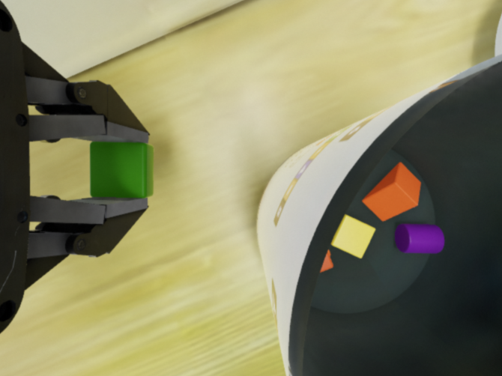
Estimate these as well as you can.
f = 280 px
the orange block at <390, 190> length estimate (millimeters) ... 55
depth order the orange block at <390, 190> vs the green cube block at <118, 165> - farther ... orange block
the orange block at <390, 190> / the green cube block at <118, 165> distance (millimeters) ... 231
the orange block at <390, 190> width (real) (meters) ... 0.036
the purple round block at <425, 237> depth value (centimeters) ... 26.2
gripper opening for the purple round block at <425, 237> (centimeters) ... 2.7
